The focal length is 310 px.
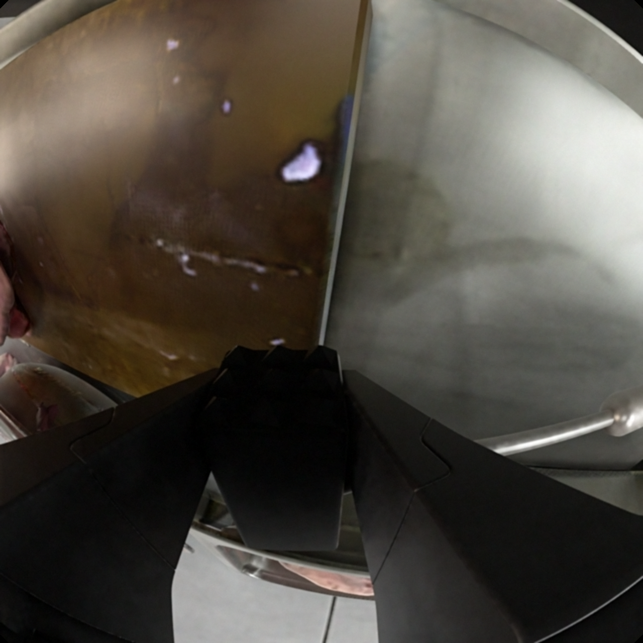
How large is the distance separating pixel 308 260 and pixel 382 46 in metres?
0.09

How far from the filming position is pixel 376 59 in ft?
0.26

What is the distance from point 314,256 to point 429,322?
0.227ft

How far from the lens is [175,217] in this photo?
0.11 m

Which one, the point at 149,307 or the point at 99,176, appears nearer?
the point at 99,176

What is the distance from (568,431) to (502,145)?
0.347 ft

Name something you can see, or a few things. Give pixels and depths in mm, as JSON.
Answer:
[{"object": "black meat mallet", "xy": [263, 476], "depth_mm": 59}]

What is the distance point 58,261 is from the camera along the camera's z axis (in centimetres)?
13.5

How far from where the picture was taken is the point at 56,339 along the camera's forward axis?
0.614 feet

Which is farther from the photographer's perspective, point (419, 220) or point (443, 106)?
point (419, 220)

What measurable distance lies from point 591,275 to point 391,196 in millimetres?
105

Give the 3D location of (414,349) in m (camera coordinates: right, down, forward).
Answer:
(0.048, 0.014, 0.154)

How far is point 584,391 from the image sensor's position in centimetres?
14.8

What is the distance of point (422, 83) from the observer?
0.08 m

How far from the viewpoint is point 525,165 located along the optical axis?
0.09 metres

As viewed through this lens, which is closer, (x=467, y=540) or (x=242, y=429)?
(x=467, y=540)

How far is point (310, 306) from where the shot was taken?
0.12m

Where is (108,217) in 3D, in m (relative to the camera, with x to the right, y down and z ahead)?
(-0.096, -0.047, 0.111)
